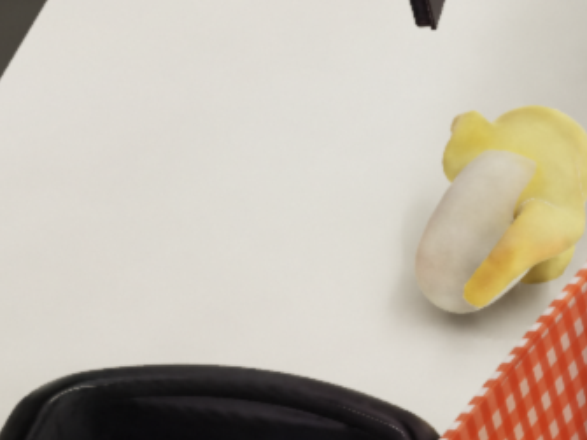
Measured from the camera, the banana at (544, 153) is 1.7 m away.
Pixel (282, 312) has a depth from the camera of 1.7 m.
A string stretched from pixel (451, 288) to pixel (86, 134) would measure 0.2 m.
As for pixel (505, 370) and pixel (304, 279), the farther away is pixel (304, 279).
